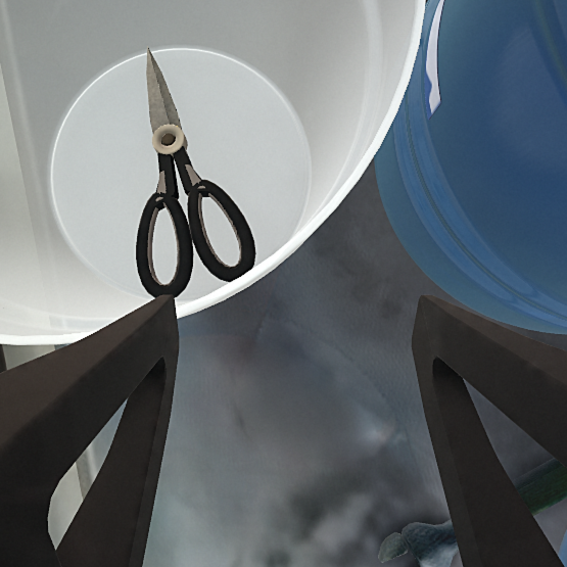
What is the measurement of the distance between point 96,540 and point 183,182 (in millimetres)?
304

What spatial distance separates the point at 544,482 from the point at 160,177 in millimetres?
360

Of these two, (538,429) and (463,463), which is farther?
(463,463)

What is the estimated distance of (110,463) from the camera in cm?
9.0

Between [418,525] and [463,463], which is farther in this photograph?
[418,525]

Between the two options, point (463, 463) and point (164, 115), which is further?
point (164, 115)

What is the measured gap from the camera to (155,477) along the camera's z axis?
3.76 inches

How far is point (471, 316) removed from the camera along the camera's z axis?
0.298 feet

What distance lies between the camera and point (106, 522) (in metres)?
0.084

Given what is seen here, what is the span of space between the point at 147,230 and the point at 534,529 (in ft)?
1.029

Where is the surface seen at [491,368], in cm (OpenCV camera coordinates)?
(3.2, 1.3, 7.7)

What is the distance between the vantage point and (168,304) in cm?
10.2

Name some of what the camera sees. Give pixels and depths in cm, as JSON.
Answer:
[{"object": "black handled scissors", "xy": [163, 117], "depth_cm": 37.5}]

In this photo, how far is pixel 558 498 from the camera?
371 millimetres

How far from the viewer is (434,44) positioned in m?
0.252

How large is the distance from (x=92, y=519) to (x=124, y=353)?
0.032m

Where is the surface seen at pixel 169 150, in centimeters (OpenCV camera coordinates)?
(-8.5, -9.9, 36.5)

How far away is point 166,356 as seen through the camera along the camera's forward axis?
0.332 feet
